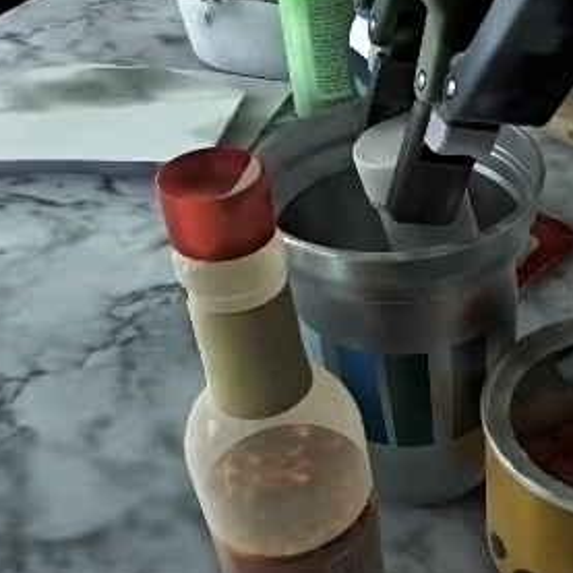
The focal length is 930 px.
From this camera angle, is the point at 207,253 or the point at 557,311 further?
the point at 557,311

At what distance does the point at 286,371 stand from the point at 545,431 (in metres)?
0.16

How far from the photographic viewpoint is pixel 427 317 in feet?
0.89

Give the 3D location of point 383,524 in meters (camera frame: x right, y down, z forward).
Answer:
(0.035, 0.085, 0.330)

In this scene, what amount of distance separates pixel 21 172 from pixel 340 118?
31.6 centimetres

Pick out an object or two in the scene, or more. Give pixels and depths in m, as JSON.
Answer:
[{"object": "white flat sheet", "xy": [85, 102], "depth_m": 0.624}, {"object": "wooden block", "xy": [569, 121], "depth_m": 0.512}]

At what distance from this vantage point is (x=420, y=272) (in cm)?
25.2

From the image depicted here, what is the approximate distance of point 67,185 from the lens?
0.56m

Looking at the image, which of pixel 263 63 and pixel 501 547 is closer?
pixel 501 547

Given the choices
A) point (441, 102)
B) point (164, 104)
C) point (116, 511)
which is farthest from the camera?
point (164, 104)

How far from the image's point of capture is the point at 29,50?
0.75 meters

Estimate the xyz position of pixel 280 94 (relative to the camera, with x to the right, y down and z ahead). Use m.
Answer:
(-0.004, -0.128, 0.620)

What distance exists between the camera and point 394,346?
280 mm

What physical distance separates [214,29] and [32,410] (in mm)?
339

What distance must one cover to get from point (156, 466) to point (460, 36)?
0.698 feet

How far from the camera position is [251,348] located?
20.1cm

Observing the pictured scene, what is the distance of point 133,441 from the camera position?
1.259 feet

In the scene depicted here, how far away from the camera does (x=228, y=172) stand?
187mm
